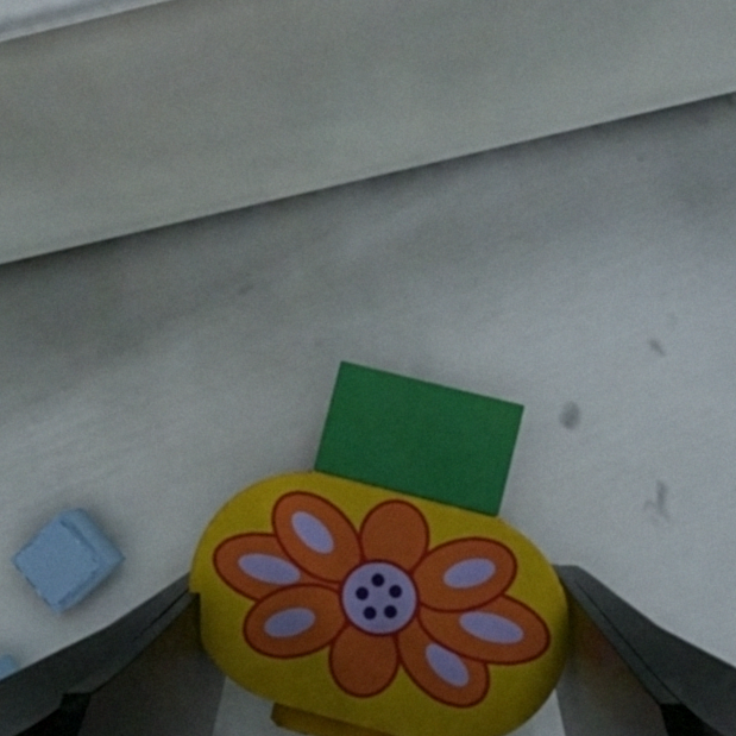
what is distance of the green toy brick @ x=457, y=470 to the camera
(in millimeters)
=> The depth is 126mm.
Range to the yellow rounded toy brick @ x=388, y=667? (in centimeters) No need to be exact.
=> That's 12cm.
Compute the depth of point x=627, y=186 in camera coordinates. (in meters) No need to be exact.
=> About 0.18m from the camera.
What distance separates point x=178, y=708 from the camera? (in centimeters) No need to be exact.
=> That's 11cm.
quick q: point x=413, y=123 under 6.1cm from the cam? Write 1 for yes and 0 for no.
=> 0
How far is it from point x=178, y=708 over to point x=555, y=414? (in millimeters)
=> Just about 101mm.
